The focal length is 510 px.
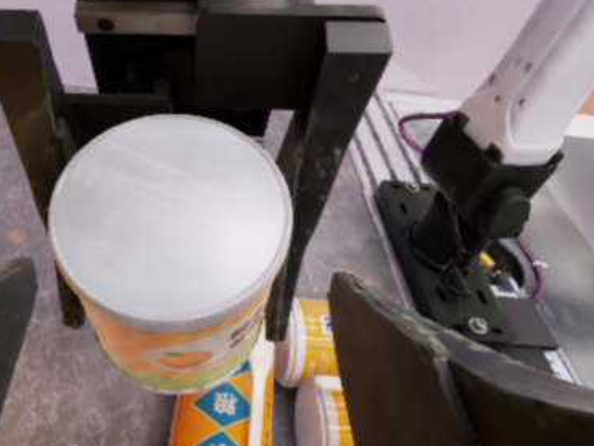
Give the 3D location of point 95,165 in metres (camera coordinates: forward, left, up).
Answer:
(0.157, 0.067, 0.019)

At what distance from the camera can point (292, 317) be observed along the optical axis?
15.51 inches

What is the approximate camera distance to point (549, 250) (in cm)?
63.3

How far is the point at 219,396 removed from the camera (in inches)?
13.14

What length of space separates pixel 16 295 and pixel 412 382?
0.311ft

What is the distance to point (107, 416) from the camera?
1.193 feet

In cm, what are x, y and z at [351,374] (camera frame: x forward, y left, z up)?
(13.6, -1.2, -3.7)

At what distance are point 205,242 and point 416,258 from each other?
0.41 m

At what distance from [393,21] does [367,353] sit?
68.0cm

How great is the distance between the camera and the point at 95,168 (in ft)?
0.52

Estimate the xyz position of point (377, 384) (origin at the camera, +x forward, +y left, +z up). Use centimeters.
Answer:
(12.0, -1.6, -3.4)

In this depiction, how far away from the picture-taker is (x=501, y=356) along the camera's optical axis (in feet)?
0.33

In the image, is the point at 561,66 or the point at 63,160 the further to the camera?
the point at 561,66

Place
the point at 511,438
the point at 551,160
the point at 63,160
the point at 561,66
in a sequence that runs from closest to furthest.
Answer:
the point at 511,438 → the point at 63,160 → the point at 561,66 → the point at 551,160

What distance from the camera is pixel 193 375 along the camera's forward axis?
0.19 m

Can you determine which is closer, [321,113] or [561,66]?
[321,113]

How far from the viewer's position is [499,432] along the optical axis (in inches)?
3.28

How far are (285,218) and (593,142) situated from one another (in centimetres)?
80.4

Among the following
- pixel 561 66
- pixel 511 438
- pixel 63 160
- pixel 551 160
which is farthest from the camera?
pixel 551 160

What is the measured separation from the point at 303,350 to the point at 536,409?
12.50 inches

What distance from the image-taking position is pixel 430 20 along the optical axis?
73.3 cm

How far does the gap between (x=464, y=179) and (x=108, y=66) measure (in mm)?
325
